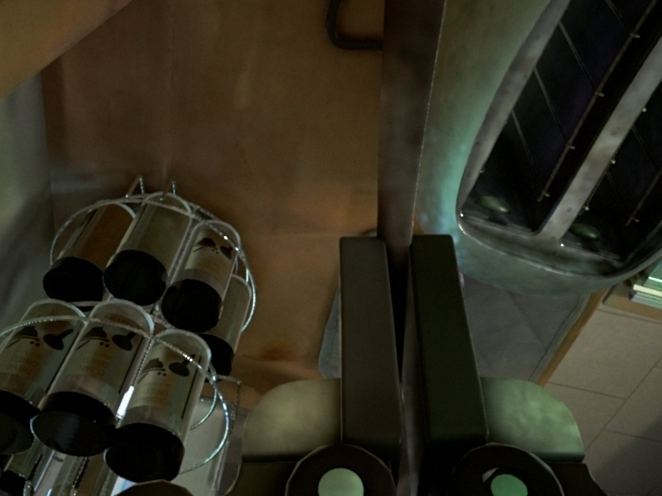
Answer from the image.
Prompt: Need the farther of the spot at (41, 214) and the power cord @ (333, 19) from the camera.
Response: The spot at (41, 214).

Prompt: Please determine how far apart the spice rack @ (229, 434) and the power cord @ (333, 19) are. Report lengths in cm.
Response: 30cm.

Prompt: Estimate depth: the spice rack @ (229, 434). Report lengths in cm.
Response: 47cm.

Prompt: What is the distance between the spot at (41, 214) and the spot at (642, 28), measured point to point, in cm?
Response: 48cm.

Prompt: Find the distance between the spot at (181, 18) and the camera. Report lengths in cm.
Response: 45cm.

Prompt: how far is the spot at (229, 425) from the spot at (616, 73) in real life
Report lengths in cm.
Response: 33cm.

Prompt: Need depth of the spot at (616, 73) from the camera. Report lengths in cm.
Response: 28cm.

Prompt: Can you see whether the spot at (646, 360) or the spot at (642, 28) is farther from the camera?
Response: The spot at (646, 360).

